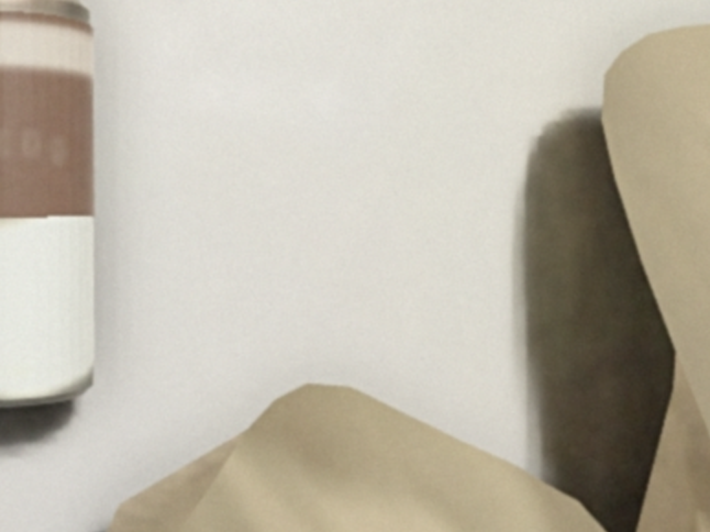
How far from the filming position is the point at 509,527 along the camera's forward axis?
0.12 metres

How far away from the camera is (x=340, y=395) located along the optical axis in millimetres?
114

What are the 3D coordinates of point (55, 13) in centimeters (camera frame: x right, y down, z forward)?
(-3.4, -2.9, 11.8)

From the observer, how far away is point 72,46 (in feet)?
0.39

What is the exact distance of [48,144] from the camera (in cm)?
11.8

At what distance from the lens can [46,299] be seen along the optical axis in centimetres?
11.9

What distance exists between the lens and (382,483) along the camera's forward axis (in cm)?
11.1

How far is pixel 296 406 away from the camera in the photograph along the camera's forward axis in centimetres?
11.3

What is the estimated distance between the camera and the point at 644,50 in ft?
0.49

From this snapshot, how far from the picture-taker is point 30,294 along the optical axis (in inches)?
4.63
